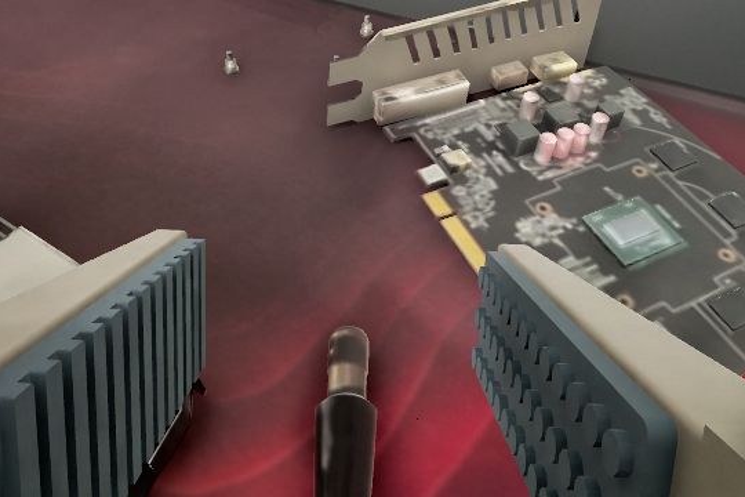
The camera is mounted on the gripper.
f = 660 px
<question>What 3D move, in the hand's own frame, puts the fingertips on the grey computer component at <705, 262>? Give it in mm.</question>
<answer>The gripper should go 116 mm right, 20 mm down and 113 mm forward.</answer>
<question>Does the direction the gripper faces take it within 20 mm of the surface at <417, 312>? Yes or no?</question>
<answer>no</answer>
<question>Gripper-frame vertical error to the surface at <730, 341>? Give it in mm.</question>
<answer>In gripper coordinates, the vertical correction needed to align with the surface at <730, 341> is 39 mm down.</answer>
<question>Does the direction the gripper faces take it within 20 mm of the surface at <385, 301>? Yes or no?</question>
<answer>no</answer>
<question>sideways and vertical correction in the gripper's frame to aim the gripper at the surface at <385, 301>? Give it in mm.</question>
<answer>The alignment correction needed for the surface at <385, 301> in the gripper's frame is 11 mm right and 30 mm down.</answer>
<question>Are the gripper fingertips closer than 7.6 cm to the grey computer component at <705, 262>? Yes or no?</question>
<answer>no</answer>
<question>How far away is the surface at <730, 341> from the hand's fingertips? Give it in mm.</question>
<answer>The surface at <730, 341> is 150 mm away.</answer>
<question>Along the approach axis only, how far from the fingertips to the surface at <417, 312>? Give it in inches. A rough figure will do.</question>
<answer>Still 4 in.</answer>
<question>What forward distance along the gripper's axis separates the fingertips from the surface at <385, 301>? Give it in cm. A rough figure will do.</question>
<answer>Approx. 10 cm.</answer>
